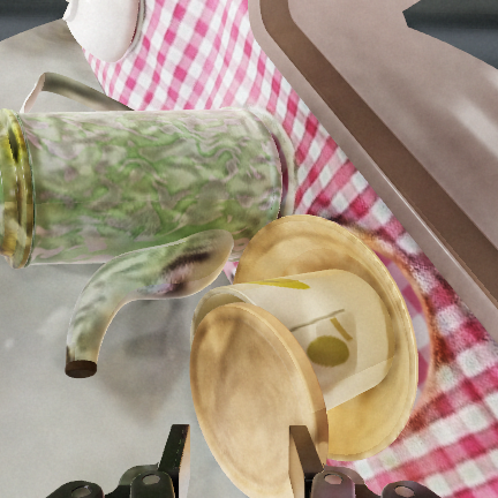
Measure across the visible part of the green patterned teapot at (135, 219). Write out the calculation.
Actual size ≈ 16.5 cm
Opposite edges: (33, 227), (278, 209)
Size in the image = √((278 - 33)² + (227 - 209)²) = 246 px
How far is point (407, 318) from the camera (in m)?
0.228
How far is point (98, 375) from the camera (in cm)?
30.5
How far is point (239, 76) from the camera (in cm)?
37.3
